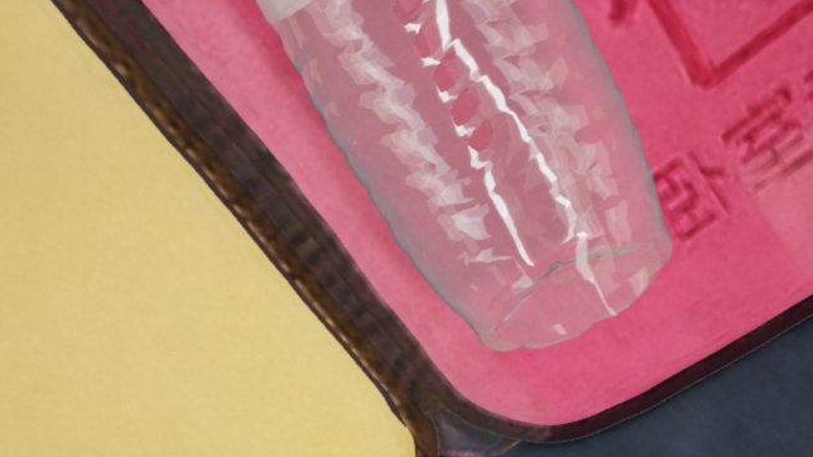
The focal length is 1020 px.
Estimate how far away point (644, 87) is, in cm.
29.7
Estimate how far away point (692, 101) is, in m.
0.30
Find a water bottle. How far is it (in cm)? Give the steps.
Position in the image: (480, 171)
Opposite edges: (368, 192), (605, 61)
Span in the image = √((605 - 368)² + (192 - 61)²) = 271 px
True span ≈ 6.5 cm
Distance from the camera = focal length · true span / span in the image = 1020 · 6.5 / 271 = 24.5 cm
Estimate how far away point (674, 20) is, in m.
0.29
